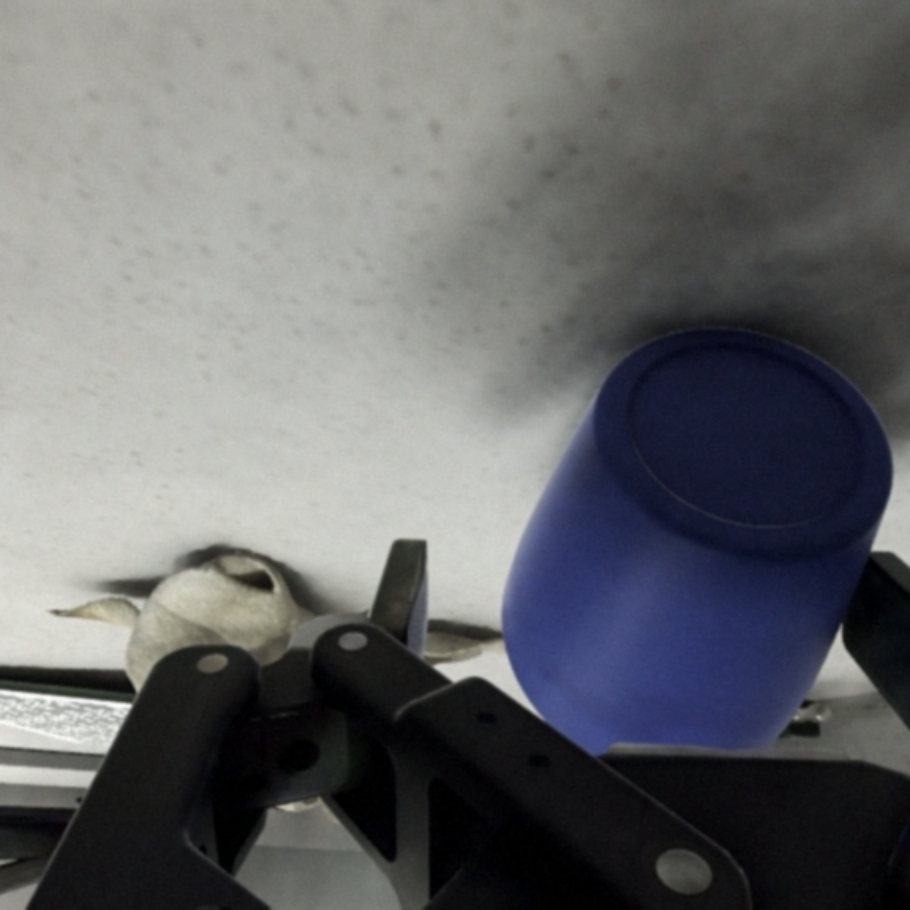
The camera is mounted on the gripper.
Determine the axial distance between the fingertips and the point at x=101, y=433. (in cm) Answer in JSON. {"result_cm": 3.5}
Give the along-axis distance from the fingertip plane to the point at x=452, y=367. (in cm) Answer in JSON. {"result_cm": 0.8}
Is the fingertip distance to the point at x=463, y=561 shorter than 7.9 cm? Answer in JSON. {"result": false}
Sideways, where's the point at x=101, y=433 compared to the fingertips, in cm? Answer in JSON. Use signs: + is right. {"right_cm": -12.9}
